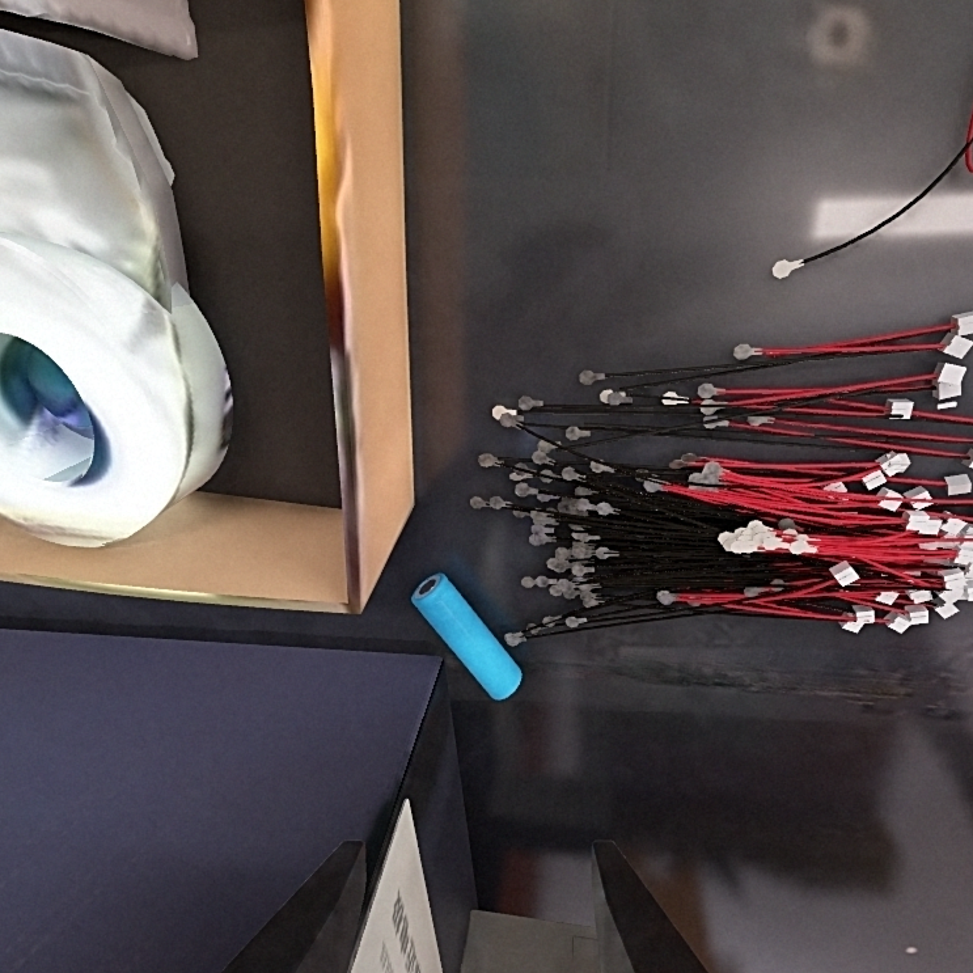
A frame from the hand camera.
(1) Compute the up-down displacement of the translucent plastic bag seen at (98, 172) from the gripper's pointing axis in the gripper's own frame.
A. 13.9 cm down B. 13.9 cm up
Solution: B
(2) how far to the white roll from gripper tips in each direction
A. 12.4 cm to the left, 9.4 cm down, 4.0 cm forward B. 12.4 cm to the right, 9.4 cm up, 4.0 cm forward C. 12.4 cm to the left, 9.4 cm up, 4.0 cm forward D. 12.4 cm to the right, 9.4 cm down, 4.0 cm forward
Solution: C
(3) How long is a straight line from the fingertips to the surface at (28, 204)?
A. 31.6 cm B. 16.2 cm
Solution: B
(4) Would you say the translucent plastic bag seen at (98, 172) is left or right of the gripper?
A. right B. left
Solution: B
